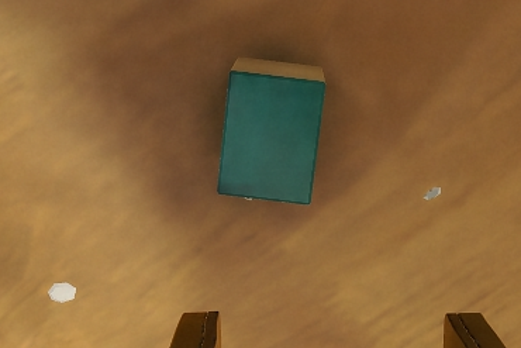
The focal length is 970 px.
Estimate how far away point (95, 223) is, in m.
0.277
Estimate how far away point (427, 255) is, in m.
0.277
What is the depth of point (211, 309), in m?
0.282
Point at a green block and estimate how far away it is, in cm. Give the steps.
Pixel: (256, 134)
Opposite edges: (224, 125), (319, 136)
Span in pixels = √((319 - 224)² + (136 - 125)²) = 96 px
True span ≈ 2.3 cm
Depth = focal length × true span / span in pixels = 970 × 2.3 / 96 = 23.2 cm
